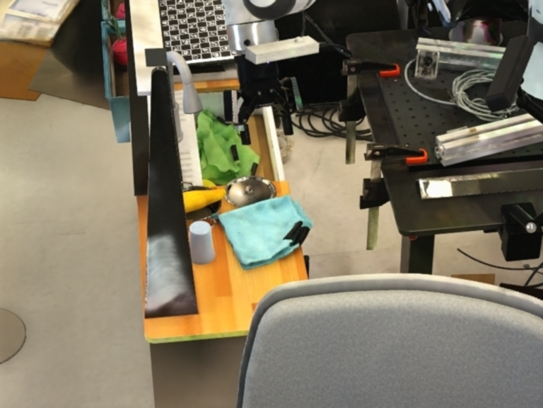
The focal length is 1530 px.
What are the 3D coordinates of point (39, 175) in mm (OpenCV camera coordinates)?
(-585, -72, 3840)

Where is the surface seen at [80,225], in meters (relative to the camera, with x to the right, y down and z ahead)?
(-0.463, 0.052, 3.690)

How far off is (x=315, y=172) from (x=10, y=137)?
802 mm

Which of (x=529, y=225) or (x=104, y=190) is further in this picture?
(x=104, y=190)

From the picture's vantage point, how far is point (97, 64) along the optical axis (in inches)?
165.69

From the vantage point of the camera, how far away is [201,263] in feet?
8.926

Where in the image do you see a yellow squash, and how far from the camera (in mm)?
[201, 197], 2791 mm

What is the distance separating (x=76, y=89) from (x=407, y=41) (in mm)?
1397

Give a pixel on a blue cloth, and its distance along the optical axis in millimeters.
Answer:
[283, 217], 2808 millimeters

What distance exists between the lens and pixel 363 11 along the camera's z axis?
4112mm

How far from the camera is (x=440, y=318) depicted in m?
2.008

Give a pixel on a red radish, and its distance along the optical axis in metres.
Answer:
(121, 47), 2.976 metres

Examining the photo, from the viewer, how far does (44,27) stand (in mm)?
4334

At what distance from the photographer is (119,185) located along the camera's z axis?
3805 millimetres

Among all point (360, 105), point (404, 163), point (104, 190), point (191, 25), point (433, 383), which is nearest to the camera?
point (433, 383)

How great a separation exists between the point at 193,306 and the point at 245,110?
37.0cm

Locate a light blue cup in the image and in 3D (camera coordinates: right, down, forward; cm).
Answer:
(202, 230), at (-12.2, 4.7, 269.2)

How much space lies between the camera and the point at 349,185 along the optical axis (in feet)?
12.458

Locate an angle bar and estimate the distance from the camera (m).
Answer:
(433, 187), 2.594 m

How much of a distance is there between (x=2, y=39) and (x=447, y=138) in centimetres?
201.2

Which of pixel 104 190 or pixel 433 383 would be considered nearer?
pixel 433 383

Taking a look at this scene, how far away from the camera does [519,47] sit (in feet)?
7.863
